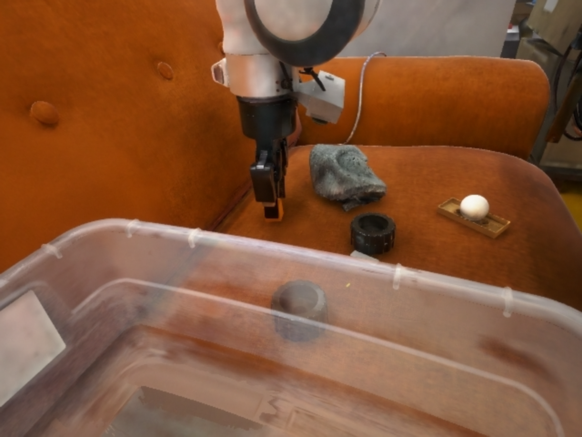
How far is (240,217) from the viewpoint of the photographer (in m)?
0.572

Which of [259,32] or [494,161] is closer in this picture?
[259,32]

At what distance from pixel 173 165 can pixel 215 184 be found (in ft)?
0.279

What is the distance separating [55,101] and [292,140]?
1.687 feet

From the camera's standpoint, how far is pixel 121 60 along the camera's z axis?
16.03 inches

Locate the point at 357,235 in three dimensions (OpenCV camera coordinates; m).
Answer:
(0.087, 0.022, 0.445)

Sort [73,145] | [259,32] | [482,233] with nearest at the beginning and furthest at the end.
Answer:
[259,32], [73,145], [482,233]

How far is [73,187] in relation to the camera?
12.60 inches

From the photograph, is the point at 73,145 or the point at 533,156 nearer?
the point at 73,145

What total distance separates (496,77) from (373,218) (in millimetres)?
480

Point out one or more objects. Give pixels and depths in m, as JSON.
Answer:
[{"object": "small tray", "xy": [492, 230], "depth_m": 0.470}, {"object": "dark toy wheel", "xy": [377, 235], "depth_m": 0.433}]

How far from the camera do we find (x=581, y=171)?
1328 mm

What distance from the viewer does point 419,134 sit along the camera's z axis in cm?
75.2

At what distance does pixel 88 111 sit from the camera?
0.357 metres

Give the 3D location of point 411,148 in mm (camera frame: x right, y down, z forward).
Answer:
(257, -148, 725)

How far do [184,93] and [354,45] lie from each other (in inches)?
24.10

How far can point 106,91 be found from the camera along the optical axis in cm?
38.0

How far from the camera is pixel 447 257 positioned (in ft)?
1.426
